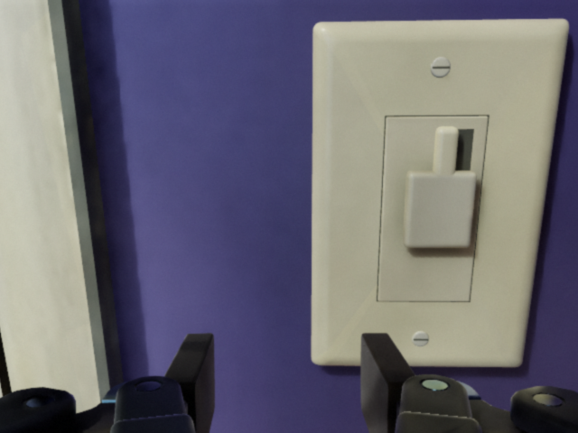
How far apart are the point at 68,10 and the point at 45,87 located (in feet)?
0.081

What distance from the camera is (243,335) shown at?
8.56 inches

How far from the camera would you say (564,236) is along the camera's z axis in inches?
7.97

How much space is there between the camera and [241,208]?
0.661 ft

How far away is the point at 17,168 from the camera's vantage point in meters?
0.189

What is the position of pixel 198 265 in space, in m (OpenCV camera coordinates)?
(-0.034, 0.018, 0.209)

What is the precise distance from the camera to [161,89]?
189 millimetres

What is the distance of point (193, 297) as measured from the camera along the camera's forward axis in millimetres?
213

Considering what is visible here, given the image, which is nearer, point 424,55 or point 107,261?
point 424,55

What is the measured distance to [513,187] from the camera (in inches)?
7.44

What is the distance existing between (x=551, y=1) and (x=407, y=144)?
6.3 centimetres

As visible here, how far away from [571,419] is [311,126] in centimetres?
12.5

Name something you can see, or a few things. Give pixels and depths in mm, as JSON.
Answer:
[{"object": "light switch", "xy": [394, 70], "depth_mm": 178}]

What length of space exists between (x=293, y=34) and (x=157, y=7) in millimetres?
45

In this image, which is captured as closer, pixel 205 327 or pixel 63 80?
pixel 63 80

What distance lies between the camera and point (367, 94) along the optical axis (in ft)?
0.592

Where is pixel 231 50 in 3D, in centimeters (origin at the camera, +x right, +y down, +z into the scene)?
(-1.9, -5.5, 18.5)
